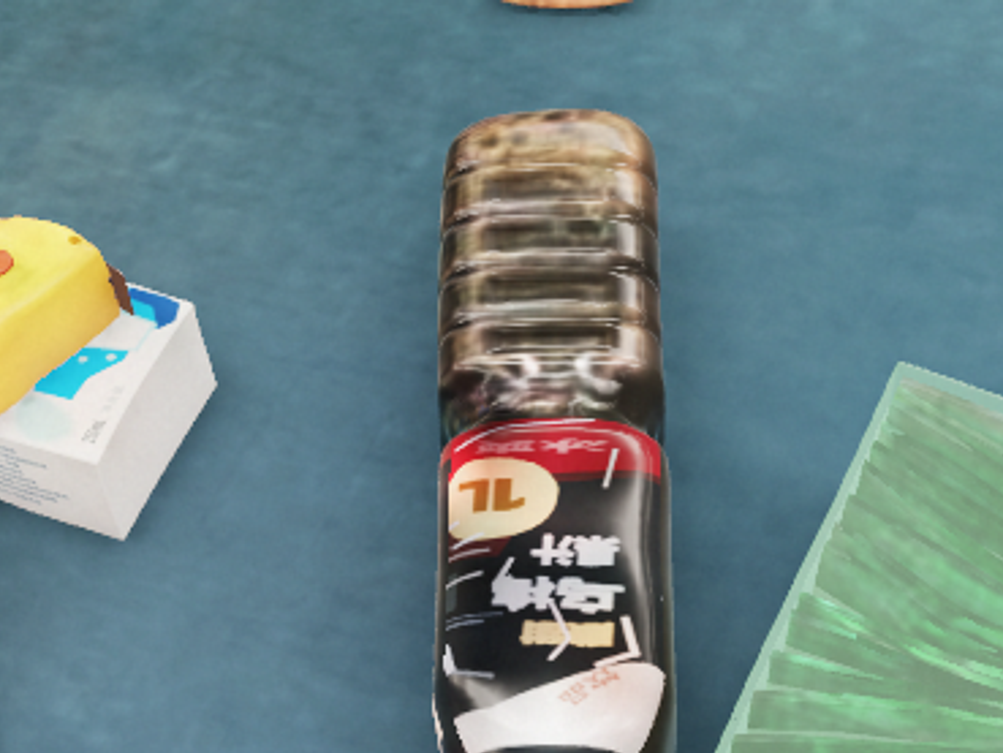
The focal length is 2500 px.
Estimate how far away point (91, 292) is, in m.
0.736
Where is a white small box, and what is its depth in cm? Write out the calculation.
Position in the image: (126, 409)
Edges: (22, 508), (201, 340)
Size in pixels = √((201 − 22)² + (508 − 340)²) = 245 px
True size ≈ 7.5 cm
Distance from the camera = focal length × true size / size in pixels = 2500 × 7.5 / 245 = 76.5 cm
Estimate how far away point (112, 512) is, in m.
0.750
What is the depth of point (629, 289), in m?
0.743
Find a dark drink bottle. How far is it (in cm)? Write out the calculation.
Position in the image: (555, 275)
Edges: (437, 489), (670, 484)
Size in pixels = √((670 − 437)² + (489 − 484)²) = 233 px
True size ≈ 6.6 cm
Distance from the camera = focal length × true size / size in pixels = 2500 × 6.6 / 233 = 70.8 cm
